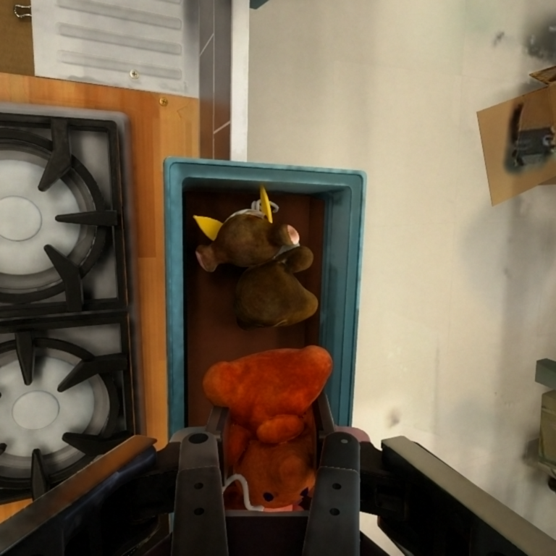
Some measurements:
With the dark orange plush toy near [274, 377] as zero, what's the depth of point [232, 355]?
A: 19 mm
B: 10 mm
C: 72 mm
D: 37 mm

C

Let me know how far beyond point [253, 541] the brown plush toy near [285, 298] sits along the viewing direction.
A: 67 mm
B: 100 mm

B

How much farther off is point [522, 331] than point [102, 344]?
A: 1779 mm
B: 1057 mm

B

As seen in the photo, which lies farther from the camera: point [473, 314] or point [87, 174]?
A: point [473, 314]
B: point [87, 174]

A

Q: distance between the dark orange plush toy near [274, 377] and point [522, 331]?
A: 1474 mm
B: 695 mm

A

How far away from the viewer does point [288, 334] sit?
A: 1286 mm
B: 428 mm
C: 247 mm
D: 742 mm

C

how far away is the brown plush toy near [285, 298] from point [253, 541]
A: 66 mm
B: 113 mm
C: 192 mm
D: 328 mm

B

